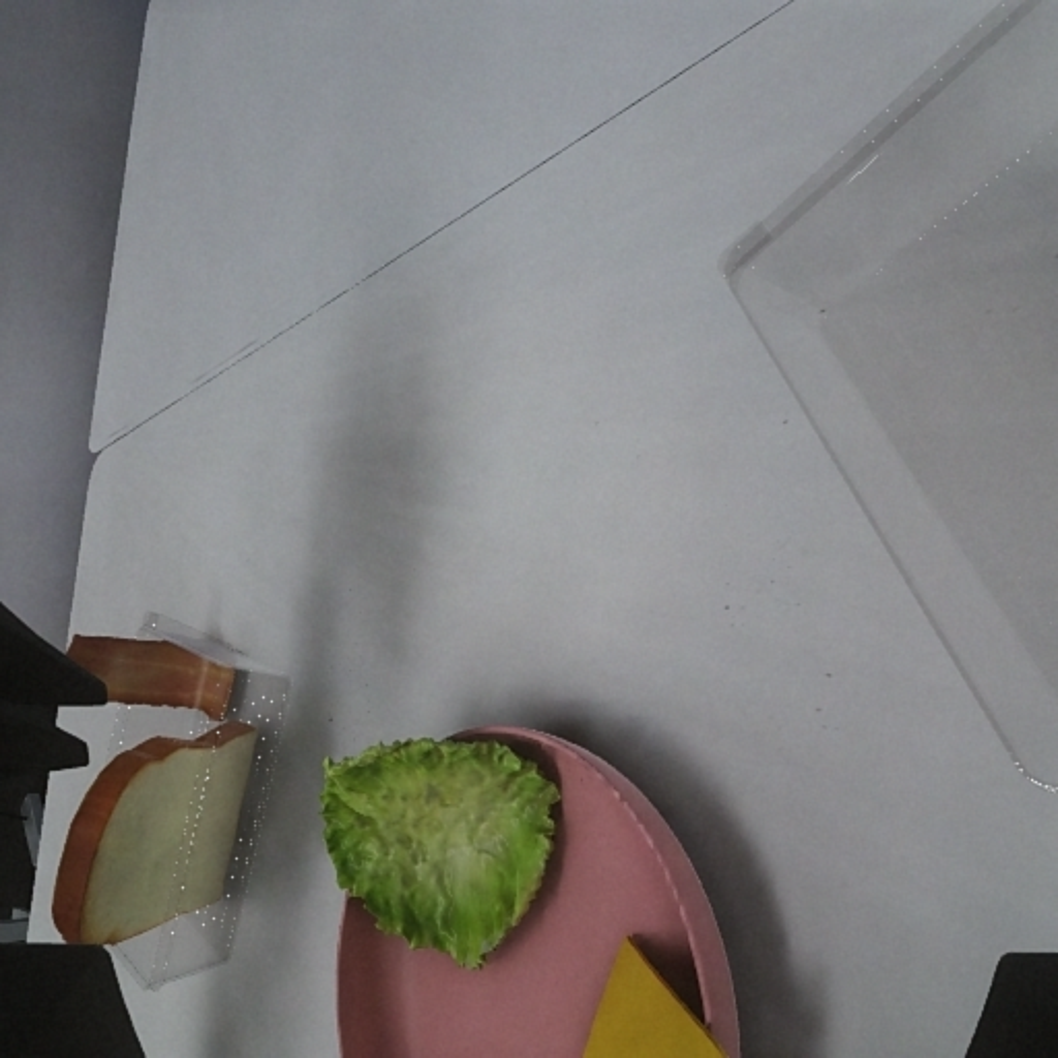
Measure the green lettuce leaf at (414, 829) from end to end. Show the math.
Real size: about 10.6 cm
Endpoints: (320, 793), (541, 879)
Size in the image = sqrt((541 - 320)^2 + (879 - 793)^2) = 237 px
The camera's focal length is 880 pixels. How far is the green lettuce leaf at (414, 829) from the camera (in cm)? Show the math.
Distance = focal length * real size / size in the image = 880 * 10.6 / 237 = 39.4 cm
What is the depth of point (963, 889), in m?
0.26
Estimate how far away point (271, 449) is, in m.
0.62
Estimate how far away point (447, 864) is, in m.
0.40
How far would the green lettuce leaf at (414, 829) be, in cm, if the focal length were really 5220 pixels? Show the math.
Distance = focal length * real size / size in the image = 5220 * 10.6 / 237 = 233.5 cm
